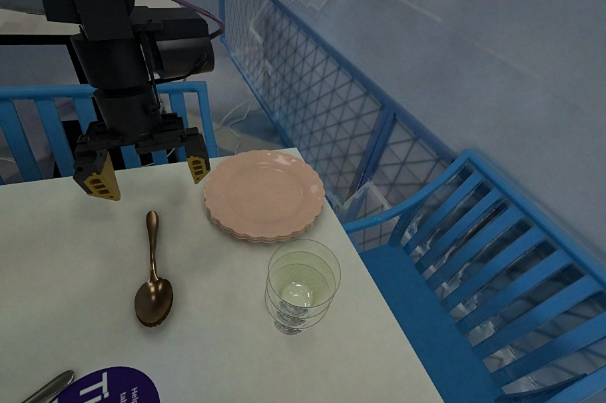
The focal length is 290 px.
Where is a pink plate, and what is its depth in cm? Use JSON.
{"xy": [268, 183], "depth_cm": 59.3}
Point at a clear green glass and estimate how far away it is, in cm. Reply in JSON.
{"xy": [292, 280], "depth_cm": 39.9}
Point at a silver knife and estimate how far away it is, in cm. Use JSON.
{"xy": [54, 383], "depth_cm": 32.1}
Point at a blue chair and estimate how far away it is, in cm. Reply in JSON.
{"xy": [466, 398], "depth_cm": 66.3}
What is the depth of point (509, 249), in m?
0.686
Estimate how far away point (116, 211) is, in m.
0.493
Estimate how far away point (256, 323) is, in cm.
41.4
